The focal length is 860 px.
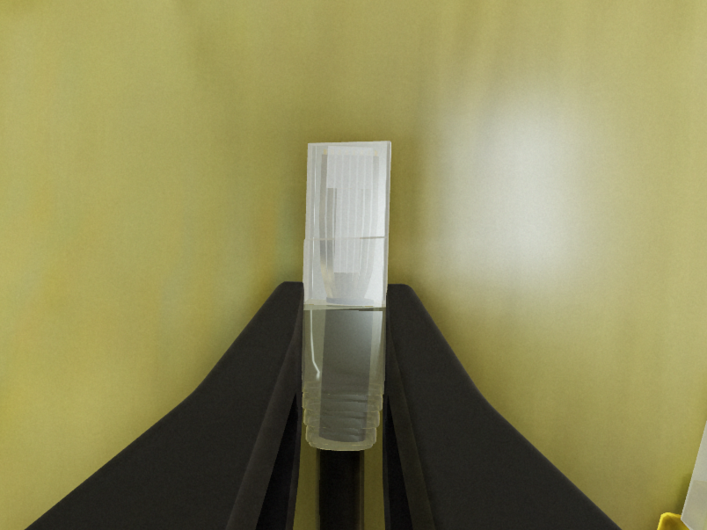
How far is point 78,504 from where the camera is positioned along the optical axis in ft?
0.21

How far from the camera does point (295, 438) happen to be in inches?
4.21

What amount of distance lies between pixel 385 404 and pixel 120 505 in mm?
49

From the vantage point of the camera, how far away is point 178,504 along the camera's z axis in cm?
6.4

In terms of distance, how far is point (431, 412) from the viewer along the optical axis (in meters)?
0.08

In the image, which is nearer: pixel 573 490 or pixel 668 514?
pixel 573 490

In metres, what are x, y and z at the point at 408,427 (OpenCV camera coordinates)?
(0.005, 0.015, 0.080)

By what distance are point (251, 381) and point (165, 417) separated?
0.01 metres

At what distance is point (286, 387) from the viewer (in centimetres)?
9.3

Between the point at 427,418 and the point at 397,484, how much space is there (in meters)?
0.03

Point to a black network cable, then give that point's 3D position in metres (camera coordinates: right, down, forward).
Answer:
(341, 503), at (-0.002, 0.033, 0.118)

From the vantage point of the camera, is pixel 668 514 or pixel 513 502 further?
pixel 668 514

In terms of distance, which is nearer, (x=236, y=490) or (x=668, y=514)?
(x=236, y=490)

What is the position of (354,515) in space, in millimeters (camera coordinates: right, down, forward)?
(0, 34, 119)

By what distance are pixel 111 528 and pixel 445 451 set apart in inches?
1.07

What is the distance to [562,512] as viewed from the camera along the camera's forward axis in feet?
0.21

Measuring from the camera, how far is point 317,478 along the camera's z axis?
0.12 m

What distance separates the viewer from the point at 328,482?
0.387 ft
